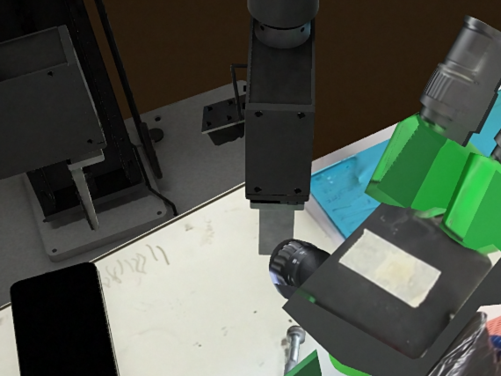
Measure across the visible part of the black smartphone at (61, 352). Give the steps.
Real size ~ 7.6 cm
Edge pixels: (18, 361), (112, 343)
Apparent size = sqrt((112 - 18)**2 + (361 - 343)**2) = 96 px
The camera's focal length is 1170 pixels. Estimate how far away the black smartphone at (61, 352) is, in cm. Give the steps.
Distance from the camera = focal length * real size / apparent size = 1170 * 7.6 / 96 = 92.6 cm
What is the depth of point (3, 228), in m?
1.626
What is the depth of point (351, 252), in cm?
67.4
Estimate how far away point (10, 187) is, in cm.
167.8
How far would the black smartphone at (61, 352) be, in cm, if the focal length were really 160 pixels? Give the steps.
Distance from the camera = focal length * real size / apparent size = 160 * 7.6 / 96 = 12.7 cm
